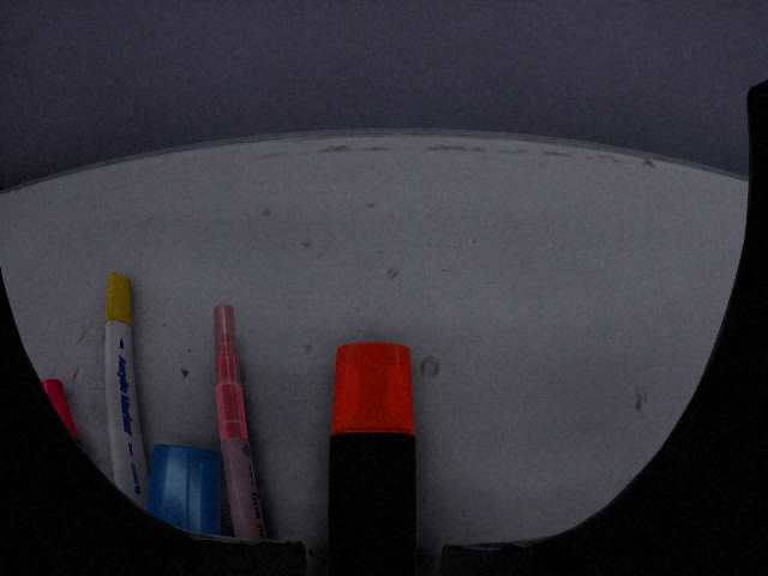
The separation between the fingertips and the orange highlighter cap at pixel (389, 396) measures five centimetres.
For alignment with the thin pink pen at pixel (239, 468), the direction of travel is left.
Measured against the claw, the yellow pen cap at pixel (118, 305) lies left.
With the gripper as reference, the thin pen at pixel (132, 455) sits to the left.
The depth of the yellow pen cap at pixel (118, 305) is fourteen centimetres.
